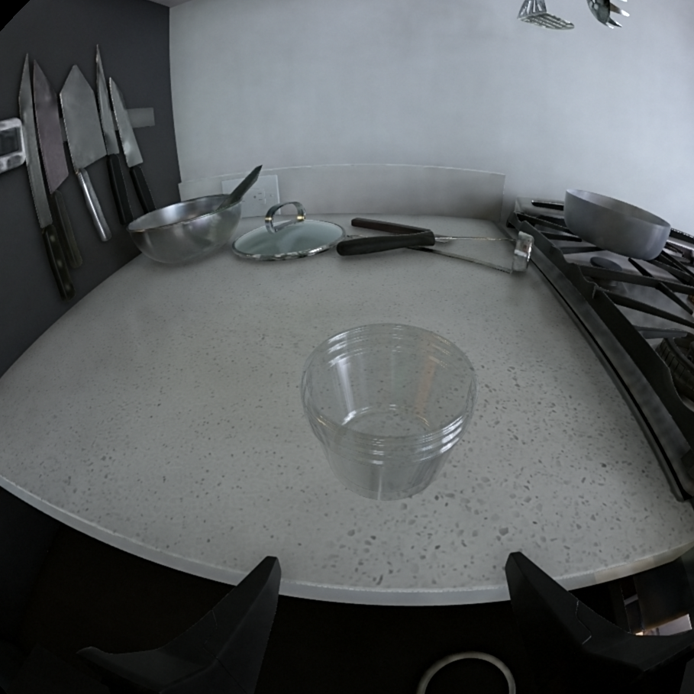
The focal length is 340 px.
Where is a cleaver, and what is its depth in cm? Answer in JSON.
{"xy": [81, 138], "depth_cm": 29.3}
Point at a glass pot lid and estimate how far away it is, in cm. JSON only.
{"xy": [301, 245], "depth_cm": 43.6}
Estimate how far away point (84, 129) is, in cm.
29.2
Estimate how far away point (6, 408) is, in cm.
20.0
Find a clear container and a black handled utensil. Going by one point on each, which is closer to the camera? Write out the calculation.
Clear container: at (377, 384), depth: about 21.0 cm
Black handled utensil: at (375, 243), depth: about 42.9 cm
Depths: 21.0 < 42.9
Closer to the camera: clear container
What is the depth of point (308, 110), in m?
0.520
